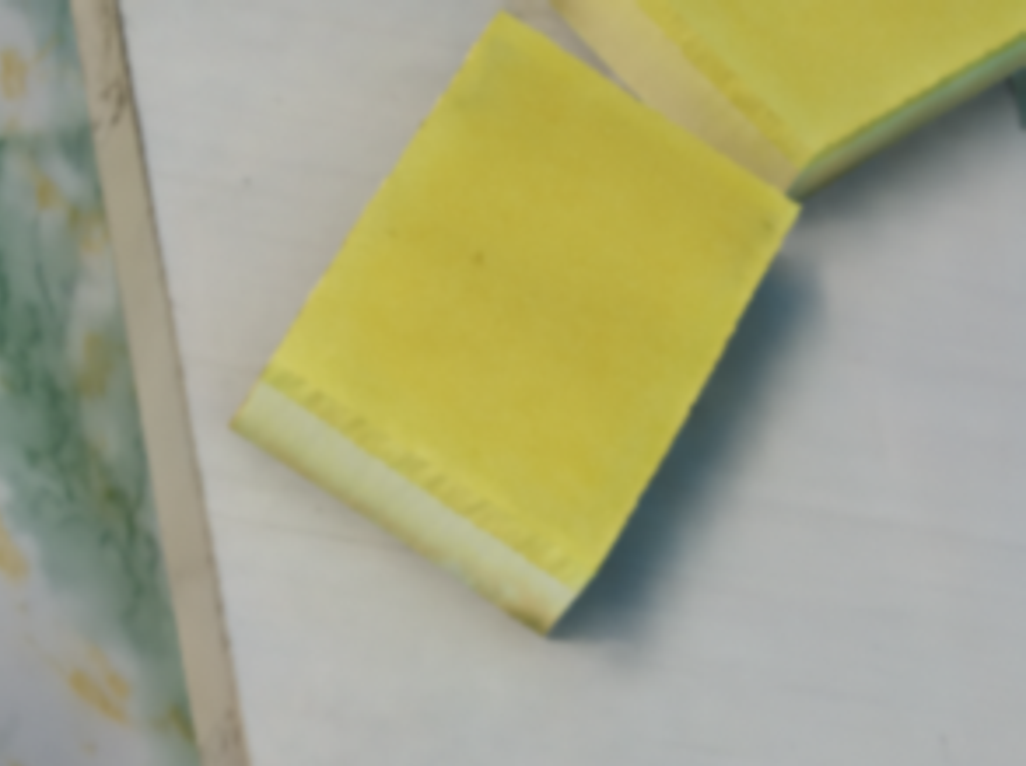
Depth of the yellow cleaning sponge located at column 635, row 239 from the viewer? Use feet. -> Around 4 ft.
